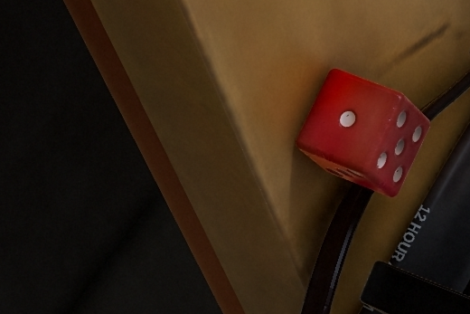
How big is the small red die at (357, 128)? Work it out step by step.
Actual span ≈ 2.0 cm
Edges: (312, 107), (415, 156)
Apparent span = sqrt((415 - 312)^2 + (156 - 107)^2) = 114 px
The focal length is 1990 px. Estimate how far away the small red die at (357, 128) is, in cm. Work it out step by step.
Depth = focal length * actual span / apparent span = 1990 * 2.0 / 114 = 34.9 cm
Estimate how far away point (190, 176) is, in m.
0.343
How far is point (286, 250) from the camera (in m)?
0.346
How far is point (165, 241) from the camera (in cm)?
71.9
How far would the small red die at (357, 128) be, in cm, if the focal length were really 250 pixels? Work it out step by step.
Depth = focal length * actual span / apparent span = 250 * 2.0 / 114 = 4.4 cm
